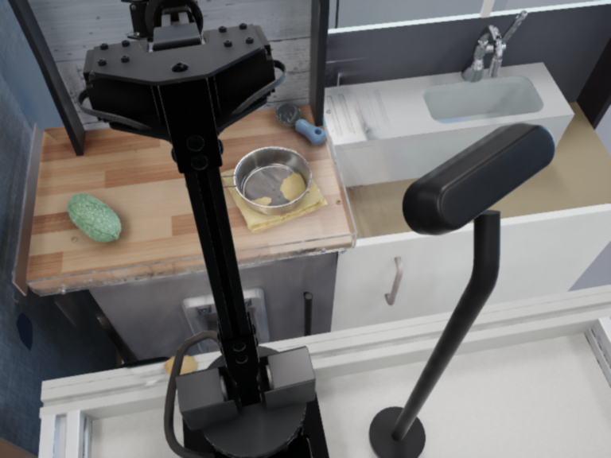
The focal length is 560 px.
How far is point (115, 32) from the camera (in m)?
0.671
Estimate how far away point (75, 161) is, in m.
0.758
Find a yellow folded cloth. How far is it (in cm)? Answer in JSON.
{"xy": [317, 196], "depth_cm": 71.7}
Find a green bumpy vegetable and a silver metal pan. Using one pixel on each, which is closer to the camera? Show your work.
Green bumpy vegetable: at (79, 206), depth ≈ 67.0 cm
Silver metal pan: at (264, 170), depth ≈ 74.4 cm
Depths: 67.0 < 74.4
Answer: green bumpy vegetable
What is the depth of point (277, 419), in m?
0.472
